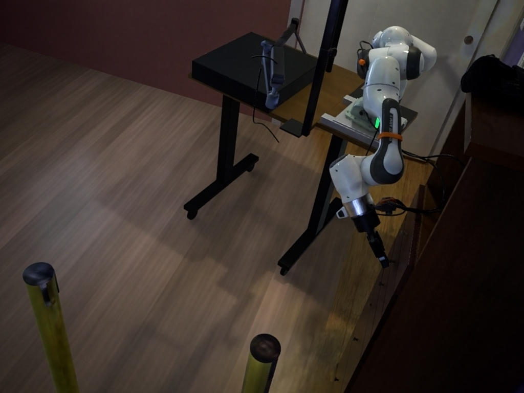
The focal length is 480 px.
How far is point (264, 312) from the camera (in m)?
2.37
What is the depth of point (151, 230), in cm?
268.0
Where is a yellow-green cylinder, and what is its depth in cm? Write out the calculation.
Pixel: (254, 371)
Edge pixels: (247, 361), (275, 367)
Size in the image = √((275 - 247)² + (367 - 361)²) = 29 px
Real size ≈ 7.0 cm
Distance from the camera = focal length · real size / size in the image = 480 · 7.0 / 29 = 115.9 cm
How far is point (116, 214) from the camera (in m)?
2.74
